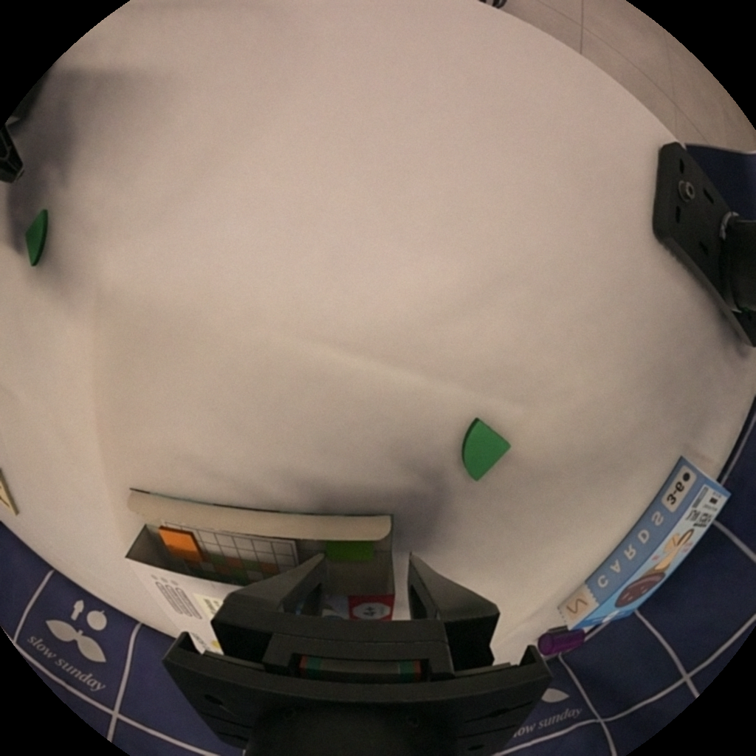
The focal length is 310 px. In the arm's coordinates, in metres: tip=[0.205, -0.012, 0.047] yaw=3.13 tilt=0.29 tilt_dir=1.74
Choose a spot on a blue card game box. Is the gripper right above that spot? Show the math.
Blue card game box: at (665, 534)
Going straight down, the gripper lands at: (367, 550)
Gap right in the picture ≈ 0.236 m
Gap up in the picture ≈ -0.029 m (measured in the arm's xy plane; from this camera angle, the point appears above the landing spot)
Picture right, in the arm's axes = (cos(yaw), sin(yaw)) = (cos(3.13), sin(3.13)) = (-1.000, 0.012)
Picture up, in the arm's axes = (-sin(yaw), cos(yaw)) = (-0.012, -1.000)
Move = gap right * picture right + gap up * picture up = 0.236 * (-1.000, 0.012) + (-0.029) * (-0.012, -1.000) = (-0.236, 0.032) m
Goal = tip + move = (0.205, -0.012) + (-0.236, 0.032) = (-0.031, 0.020) m
Length of the move = sqrt((-0.236)^2 + 0.032^2) = 0.238 m
Lined up (within 0.02 m)? 0.238 >= 0.02, so no
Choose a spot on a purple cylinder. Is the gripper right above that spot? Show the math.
Purple cylinder: at (571, 638)
Going straight down, the gripper lands at: (367, 550)
Gap right in the picture ≈ 0.230 m
Gap up in the picture ≈ -0.218 m
Picture right, in the arm's axes = (cos(yaw), sin(yaw)) = (cos(3.13), sin(3.13)) = (-1.000, 0.012)
Picture up, in the arm's axes = (-sin(yaw), cos(yaw)) = (-0.012, -1.000)
Move = gap right * picture right + gap up * picture up = 0.230 * (-1.000, 0.012) + (-0.218) * (-0.012, -1.000) = (-0.227, 0.221) m
Goal = tip + move = (0.205, -0.012) + (-0.227, 0.221) = (-0.022, 0.209) m
Length of the move = sqrt((-0.227)^2 + 0.221^2) = 0.317 m
Lined up (within 0.02 m)? 0.317 >= 0.02, so no
